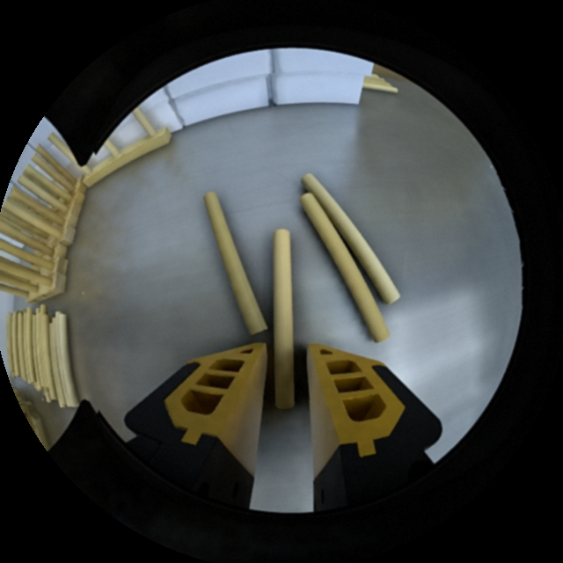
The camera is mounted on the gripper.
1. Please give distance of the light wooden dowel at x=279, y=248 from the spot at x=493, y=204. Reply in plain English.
The estimated distance from the spot at x=493, y=204 to the light wooden dowel at x=279, y=248 is 9.4 inches.
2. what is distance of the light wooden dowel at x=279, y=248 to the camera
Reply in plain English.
The light wooden dowel at x=279, y=248 appears at a camera distance of 3.9 inches.
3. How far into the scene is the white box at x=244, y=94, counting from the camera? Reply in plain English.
The white box at x=244, y=94 sits 5.2 inches from the camera.
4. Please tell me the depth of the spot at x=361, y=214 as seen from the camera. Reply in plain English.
From the lens, the spot at x=361, y=214 is about 4.5 inches away.
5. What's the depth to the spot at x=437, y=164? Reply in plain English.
The range from the camera to the spot at x=437, y=164 is 4.9 inches.
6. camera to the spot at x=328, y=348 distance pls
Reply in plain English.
Seen from the camera, the spot at x=328, y=348 lies at a depth of 3.2 inches.
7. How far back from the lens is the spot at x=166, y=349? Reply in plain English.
The depth at the spot at x=166, y=349 is 3.9 inches.
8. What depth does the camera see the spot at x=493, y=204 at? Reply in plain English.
Along the camera's viewing axis, the spot at x=493, y=204 is 4.5 inches out.
